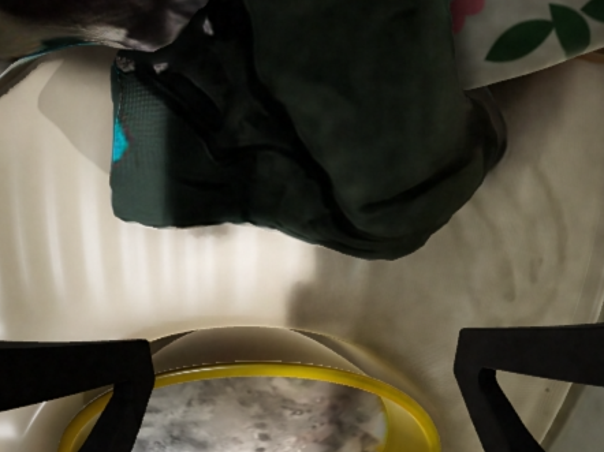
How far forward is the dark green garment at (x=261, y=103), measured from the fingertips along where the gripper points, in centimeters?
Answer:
Roughly 4.0 cm.
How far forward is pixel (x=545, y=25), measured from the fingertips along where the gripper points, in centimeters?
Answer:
Roughly 1.3 cm.
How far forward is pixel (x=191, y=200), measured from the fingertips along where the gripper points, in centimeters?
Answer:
Roughly 6.8 cm.
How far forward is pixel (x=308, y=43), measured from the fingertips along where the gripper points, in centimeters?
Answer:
Roughly 1.4 cm.
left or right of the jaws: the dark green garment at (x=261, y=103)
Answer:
Left.
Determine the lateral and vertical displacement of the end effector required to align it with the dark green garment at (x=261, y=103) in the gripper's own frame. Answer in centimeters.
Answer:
Left by 1.5 cm, up by 7.8 cm.
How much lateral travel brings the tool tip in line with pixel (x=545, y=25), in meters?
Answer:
Right by 0.090 m.
